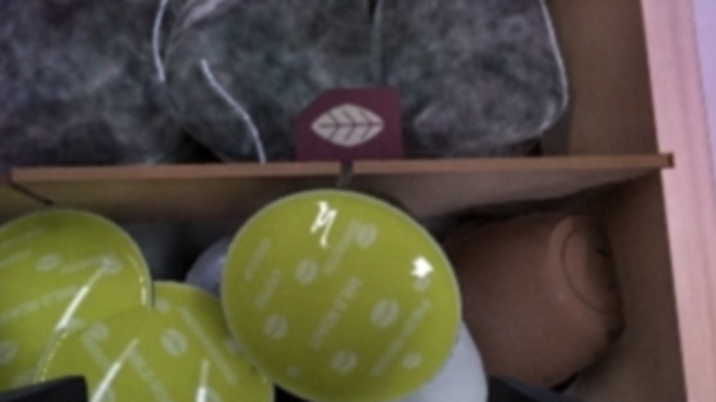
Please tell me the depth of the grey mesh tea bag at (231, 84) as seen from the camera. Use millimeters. 160 mm
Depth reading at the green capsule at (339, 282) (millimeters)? 147 mm
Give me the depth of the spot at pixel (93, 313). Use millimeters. 162 mm
